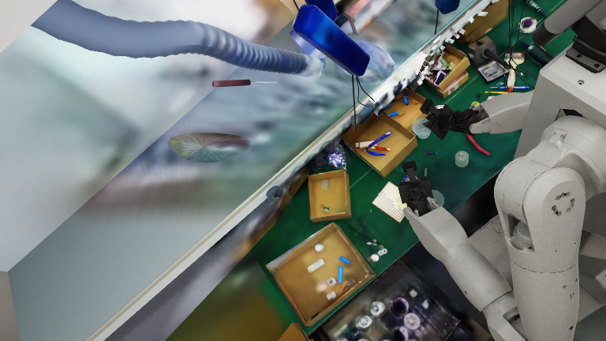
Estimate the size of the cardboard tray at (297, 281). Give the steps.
Actual size: about 31.5 cm
Opposite edges: (286, 296), (357, 249)
Size in pixels = sqrt((357 - 286)^2 + (296 - 249)^2) = 85 px
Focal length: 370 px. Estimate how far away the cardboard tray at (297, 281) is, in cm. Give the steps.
Distance = focal length * actual size / size in pixels = 370 * 31.5 / 85 = 137.1 cm
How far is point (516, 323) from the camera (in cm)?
88.3
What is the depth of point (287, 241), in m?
1.510
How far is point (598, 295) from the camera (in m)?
1.304
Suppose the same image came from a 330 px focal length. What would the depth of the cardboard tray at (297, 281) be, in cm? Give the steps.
Distance = focal length * actual size / size in pixels = 330 * 31.5 / 85 = 122.3 cm
